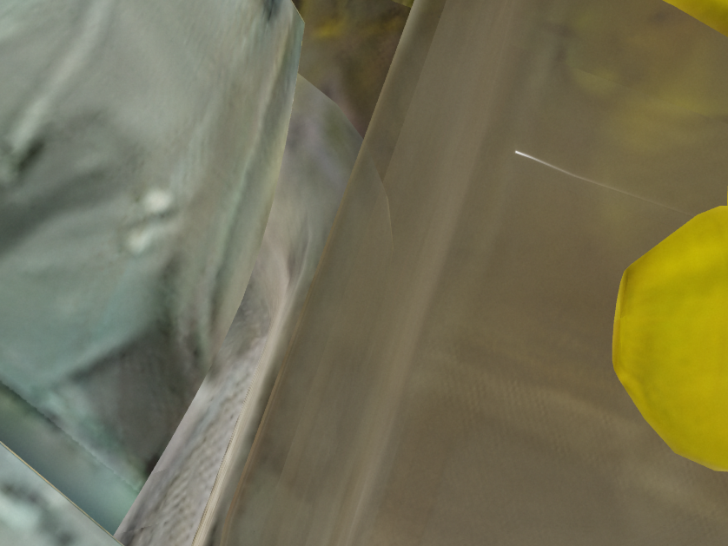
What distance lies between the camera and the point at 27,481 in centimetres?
13.4

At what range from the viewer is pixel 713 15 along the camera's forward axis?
0.09 m

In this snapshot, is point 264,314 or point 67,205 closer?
point 67,205

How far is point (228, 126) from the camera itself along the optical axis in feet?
0.47

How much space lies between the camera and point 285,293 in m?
0.19

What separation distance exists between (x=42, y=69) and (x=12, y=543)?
72 mm

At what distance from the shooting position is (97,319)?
0.491ft

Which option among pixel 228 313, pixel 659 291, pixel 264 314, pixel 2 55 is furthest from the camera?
pixel 264 314

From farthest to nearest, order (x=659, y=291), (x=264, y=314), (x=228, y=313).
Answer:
1. (x=264, y=314)
2. (x=228, y=313)
3. (x=659, y=291)

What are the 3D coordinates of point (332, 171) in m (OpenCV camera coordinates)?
(-0.006, -0.018, 0.163)

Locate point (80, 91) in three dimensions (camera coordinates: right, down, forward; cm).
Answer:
(-4.3, -2.8, 13.6)

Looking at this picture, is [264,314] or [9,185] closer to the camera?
[9,185]

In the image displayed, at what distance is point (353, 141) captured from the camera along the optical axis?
0.542 ft

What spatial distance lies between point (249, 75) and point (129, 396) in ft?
0.19

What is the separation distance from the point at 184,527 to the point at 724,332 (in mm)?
154

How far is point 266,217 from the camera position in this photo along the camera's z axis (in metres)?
0.15

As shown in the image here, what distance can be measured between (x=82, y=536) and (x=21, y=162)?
58 mm

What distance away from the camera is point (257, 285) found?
22.2cm

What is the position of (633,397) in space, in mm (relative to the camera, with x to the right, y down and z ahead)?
(26, 12, 86)

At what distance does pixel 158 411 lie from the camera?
155 mm

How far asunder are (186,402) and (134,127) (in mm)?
48
